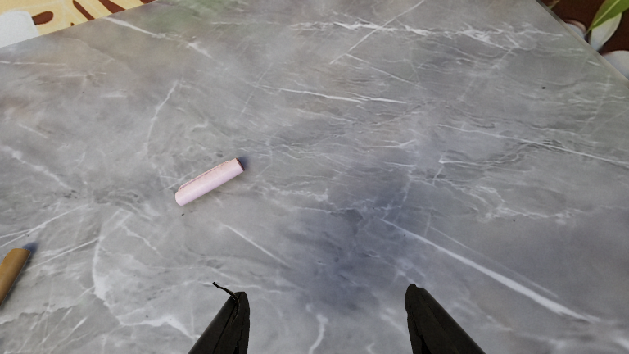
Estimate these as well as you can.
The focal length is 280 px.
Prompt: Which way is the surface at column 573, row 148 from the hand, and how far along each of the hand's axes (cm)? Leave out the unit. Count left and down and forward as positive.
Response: (-19.5, -0.8, 13.4)

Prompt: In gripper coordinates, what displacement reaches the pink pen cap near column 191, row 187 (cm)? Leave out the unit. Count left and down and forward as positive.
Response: (10.5, 2.6, 13.5)

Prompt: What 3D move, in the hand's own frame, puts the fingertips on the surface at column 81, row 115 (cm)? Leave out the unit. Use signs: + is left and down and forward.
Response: (25.7, -0.6, 23.6)

